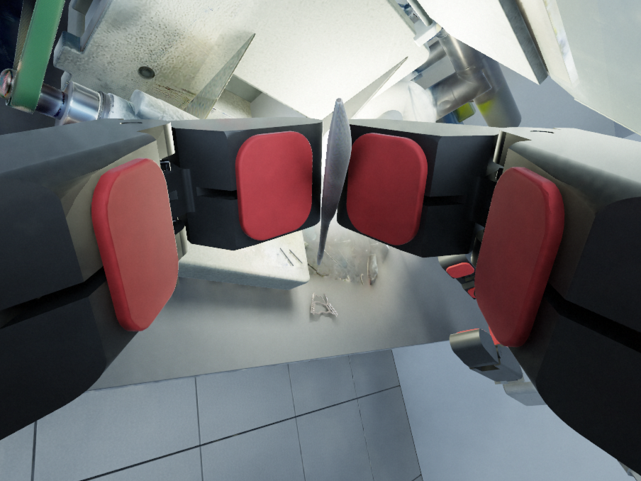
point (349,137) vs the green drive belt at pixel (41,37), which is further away My answer is the green drive belt at pixel (41,37).
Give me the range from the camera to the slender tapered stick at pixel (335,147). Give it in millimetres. Maybe 102 millimetres.
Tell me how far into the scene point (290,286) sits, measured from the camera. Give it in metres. Roughly 0.494 metres from the viewpoint.
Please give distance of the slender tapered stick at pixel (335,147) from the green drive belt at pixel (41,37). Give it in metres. Around 0.221 metres.
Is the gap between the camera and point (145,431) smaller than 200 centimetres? Yes
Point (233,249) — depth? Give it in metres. Close to 0.120 metres.
